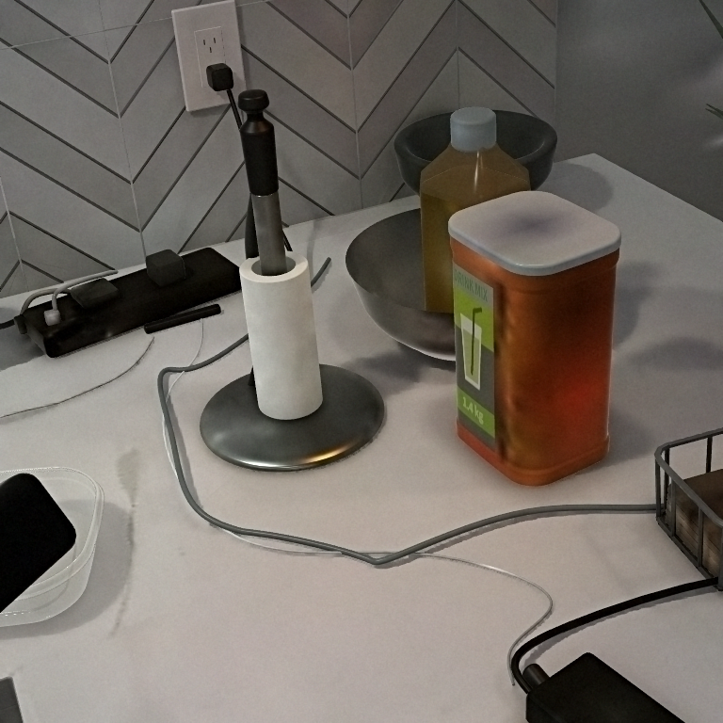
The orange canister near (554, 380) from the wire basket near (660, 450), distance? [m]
0.104 m.

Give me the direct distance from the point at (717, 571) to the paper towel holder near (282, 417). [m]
0.423 m.

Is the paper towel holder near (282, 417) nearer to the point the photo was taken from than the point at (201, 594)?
No.

